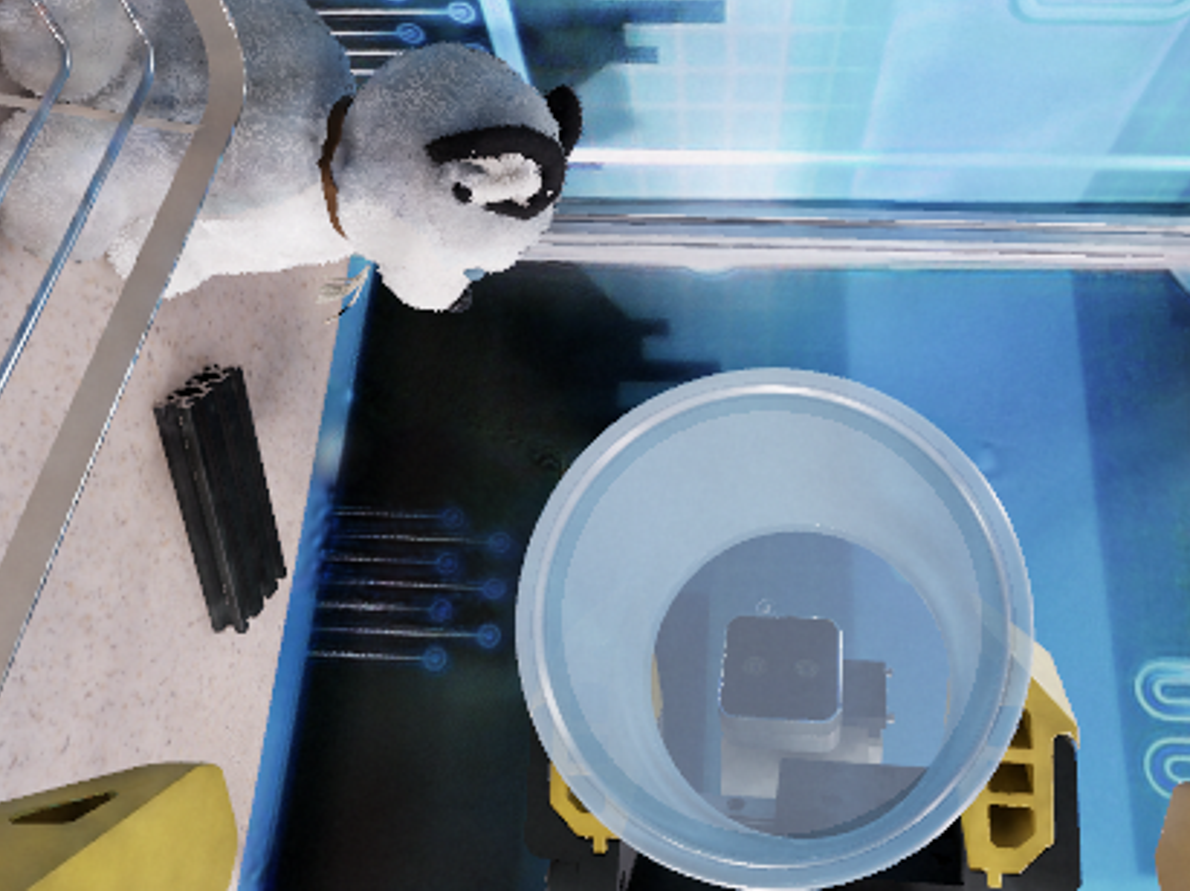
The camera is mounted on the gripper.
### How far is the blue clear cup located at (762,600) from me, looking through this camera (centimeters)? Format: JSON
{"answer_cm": 12.0}

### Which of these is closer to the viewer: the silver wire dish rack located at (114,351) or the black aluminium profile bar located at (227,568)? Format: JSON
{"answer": "silver wire dish rack"}

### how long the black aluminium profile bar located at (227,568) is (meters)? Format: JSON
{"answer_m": 0.151}

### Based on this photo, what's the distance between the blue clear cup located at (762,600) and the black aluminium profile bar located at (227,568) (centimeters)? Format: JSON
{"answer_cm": 50.1}

